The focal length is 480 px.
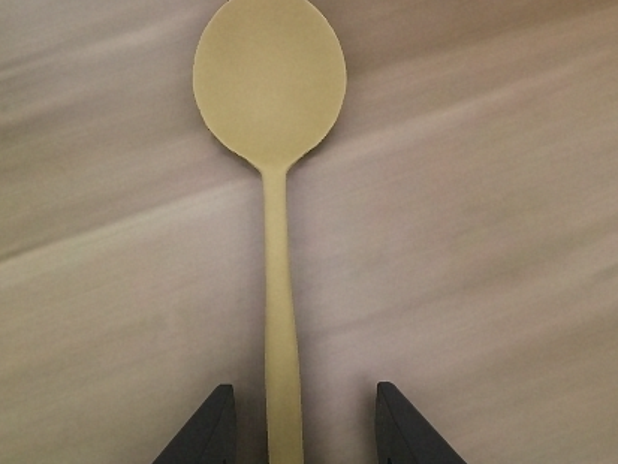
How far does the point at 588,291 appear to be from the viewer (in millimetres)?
133

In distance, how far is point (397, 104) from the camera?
141 millimetres

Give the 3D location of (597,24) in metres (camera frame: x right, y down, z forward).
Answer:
(0.085, -0.061, 0.149)

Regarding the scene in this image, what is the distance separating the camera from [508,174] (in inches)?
5.46

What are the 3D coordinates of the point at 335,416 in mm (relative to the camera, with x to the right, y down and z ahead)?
(7, 48, 124)

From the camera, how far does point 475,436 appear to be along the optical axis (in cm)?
12.5

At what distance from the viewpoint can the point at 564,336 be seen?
131 mm

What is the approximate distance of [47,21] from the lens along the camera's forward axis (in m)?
0.141

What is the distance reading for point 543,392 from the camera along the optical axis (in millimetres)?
127

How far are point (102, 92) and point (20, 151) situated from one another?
1.13 inches

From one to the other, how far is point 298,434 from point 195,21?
0.119 m

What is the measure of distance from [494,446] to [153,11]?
0.154m

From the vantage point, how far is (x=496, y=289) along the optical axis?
0.132 meters

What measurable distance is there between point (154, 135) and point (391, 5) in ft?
0.263

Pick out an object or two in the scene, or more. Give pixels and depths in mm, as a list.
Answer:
- yellow spoon (264, 105): 136 mm
